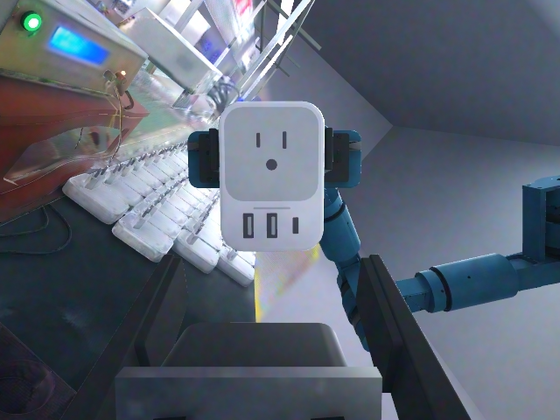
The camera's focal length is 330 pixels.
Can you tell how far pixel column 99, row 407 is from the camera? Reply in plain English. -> That's 76 mm.
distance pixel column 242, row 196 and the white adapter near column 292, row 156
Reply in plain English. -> Approximately 36 mm.
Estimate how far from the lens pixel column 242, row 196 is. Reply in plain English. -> 189 mm, roughly.
